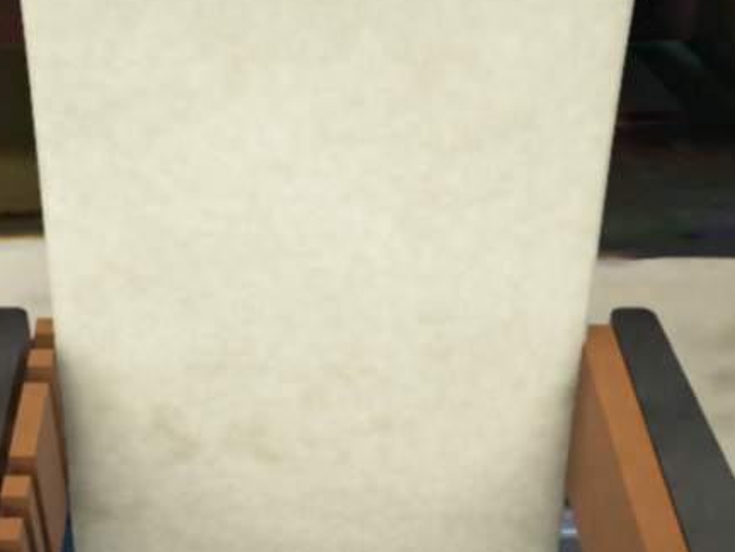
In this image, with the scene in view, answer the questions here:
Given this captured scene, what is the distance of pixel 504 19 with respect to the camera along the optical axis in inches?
3.59

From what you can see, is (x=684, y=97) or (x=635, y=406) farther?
(x=684, y=97)

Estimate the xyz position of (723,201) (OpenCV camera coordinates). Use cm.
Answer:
(7.4, -1.5, 25.5)

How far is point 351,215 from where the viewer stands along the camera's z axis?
98 millimetres

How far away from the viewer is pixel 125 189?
0.095 metres

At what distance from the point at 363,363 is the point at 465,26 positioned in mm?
30

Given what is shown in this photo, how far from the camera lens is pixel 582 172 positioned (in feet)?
0.321

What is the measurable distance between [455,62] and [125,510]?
0.050m

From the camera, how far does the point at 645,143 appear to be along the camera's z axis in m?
0.286

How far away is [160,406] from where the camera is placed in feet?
0.340

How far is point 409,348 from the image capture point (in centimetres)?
10.3

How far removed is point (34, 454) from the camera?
90 millimetres

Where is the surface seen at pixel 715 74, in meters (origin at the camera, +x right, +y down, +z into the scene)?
(0.093, -0.054, 0.332)

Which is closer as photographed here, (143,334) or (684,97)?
(143,334)

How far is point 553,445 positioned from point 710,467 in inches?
0.69

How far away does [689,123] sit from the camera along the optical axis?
0.298 meters

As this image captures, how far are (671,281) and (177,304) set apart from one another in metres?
0.134

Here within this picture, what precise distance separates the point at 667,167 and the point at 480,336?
180 mm

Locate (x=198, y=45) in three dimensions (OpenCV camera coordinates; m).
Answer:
(-0.013, -0.018, 0.090)

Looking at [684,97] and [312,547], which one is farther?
[684,97]
